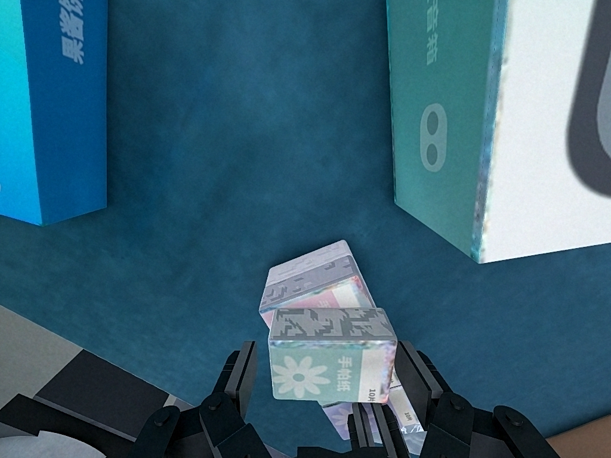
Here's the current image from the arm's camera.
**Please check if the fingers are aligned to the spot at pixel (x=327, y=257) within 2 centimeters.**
No

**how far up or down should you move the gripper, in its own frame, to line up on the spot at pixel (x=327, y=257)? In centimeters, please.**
Up: 5 centimeters

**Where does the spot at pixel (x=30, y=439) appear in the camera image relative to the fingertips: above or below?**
Below

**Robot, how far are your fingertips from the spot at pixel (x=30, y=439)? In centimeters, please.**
Around 37 centimeters

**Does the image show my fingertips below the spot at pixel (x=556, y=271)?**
Yes

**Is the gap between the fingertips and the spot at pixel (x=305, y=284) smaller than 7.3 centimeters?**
Yes

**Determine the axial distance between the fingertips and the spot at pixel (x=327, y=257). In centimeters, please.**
Around 3 centimeters

